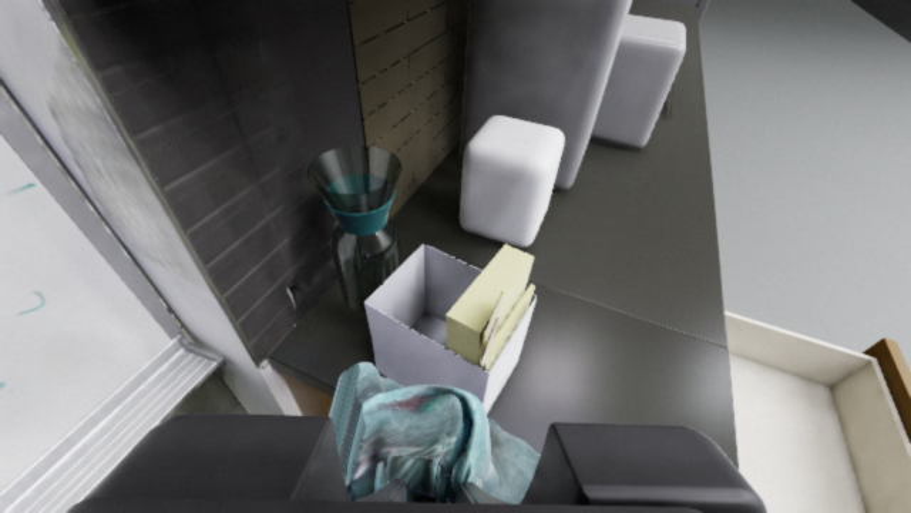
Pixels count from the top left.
Q1. my fingertips and the glass coffee jug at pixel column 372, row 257, less than 8 in apart? Return a boolean.
A1. False

